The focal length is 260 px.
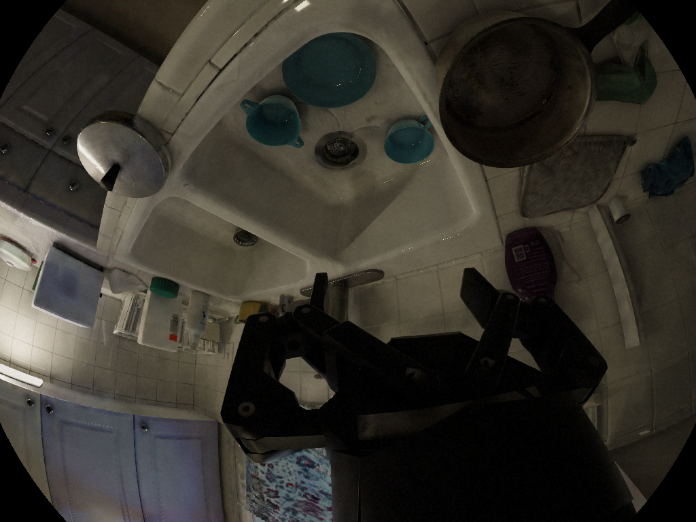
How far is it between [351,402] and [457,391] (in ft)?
0.107

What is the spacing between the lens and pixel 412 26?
0.512ft

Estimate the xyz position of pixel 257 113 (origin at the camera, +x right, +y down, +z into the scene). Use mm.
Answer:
(-167, -271, 415)

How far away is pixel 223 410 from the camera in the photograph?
0.206 ft

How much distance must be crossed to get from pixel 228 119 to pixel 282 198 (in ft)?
0.679

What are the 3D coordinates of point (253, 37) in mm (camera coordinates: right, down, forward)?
(-82, -194, 161)

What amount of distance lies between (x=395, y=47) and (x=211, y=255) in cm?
80.4

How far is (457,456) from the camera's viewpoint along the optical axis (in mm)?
33

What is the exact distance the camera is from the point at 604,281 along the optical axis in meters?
0.352

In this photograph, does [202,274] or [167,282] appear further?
[202,274]

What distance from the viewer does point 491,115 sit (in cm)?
23.2

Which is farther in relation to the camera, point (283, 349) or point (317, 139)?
point (317, 139)

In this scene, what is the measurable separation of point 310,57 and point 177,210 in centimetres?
60.8

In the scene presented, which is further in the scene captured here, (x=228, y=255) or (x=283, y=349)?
(x=228, y=255)

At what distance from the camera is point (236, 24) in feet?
0.477

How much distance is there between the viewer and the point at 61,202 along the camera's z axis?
0.406 meters

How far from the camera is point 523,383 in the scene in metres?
0.069
